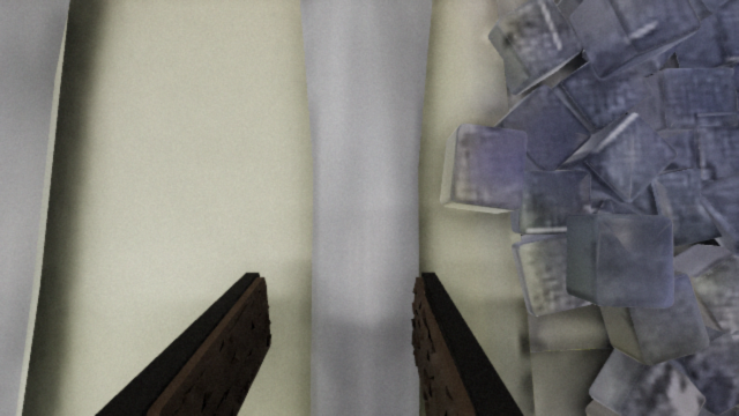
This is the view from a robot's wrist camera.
For this image, determine the depth of the small mottled block located at <544, 276>. 109 mm.
Looking at this photo, what's the depth of the blue-grey block located at <597, 265>? 95 mm.
Tell me how far it is between pixel <256, 280> and the small mottled block located at <544, 276>. 105 mm.
